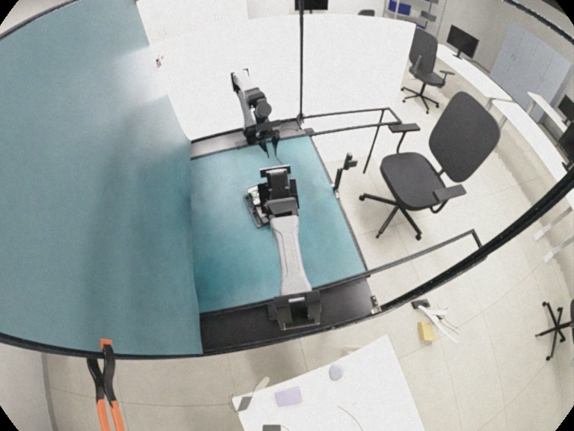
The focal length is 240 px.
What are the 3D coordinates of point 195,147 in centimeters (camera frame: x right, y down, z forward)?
(-56.0, -41.4, 133.8)

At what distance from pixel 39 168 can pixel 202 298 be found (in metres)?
0.771

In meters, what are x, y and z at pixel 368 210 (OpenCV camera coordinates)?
(0.690, -0.041, 1.920)

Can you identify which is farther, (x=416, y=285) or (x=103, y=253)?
(x=416, y=285)

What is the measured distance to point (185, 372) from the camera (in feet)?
4.288

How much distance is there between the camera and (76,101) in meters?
0.341

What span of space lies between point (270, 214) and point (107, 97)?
1.895 feet

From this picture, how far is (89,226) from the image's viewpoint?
1.239 ft

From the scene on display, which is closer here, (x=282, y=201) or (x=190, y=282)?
(x=282, y=201)

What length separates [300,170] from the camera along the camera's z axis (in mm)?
1201

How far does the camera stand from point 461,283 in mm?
1537

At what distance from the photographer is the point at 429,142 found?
149.0 cm

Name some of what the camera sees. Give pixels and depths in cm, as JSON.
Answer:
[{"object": "box", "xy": [296, 398], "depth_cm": 67.7}]

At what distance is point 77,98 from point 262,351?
1.610 meters

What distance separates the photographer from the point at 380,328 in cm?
143.7

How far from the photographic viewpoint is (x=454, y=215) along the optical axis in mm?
1860

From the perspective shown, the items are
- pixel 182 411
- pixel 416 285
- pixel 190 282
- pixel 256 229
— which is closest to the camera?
pixel 190 282

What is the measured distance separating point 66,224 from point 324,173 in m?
1.095
